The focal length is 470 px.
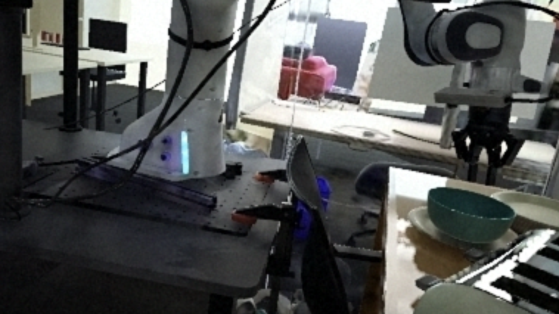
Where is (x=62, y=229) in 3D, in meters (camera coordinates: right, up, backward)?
(-0.326, -0.109, -0.692)

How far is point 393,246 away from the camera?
2.988 ft

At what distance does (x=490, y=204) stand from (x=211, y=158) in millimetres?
612

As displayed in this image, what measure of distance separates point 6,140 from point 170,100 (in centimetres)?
25.0

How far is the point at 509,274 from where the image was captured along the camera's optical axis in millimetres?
468

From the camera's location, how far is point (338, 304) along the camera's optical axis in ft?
2.451

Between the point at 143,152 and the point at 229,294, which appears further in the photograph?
the point at 143,152

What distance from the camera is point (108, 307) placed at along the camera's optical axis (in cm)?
187.5

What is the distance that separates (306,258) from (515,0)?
0.613 m

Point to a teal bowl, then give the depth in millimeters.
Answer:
(485,220), 908 millimeters

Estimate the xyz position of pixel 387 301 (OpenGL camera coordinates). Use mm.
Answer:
(161, -217, -723)

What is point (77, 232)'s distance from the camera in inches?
27.15

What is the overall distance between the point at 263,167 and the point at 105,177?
0.371 metres

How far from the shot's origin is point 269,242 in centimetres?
74.1

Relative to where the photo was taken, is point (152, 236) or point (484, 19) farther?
point (484, 19)

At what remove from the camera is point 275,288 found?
818mm

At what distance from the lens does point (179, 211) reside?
785 mm

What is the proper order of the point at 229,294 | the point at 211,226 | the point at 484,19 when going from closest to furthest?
the point at 229,294 → the point at 211,226 → the point at 484,19
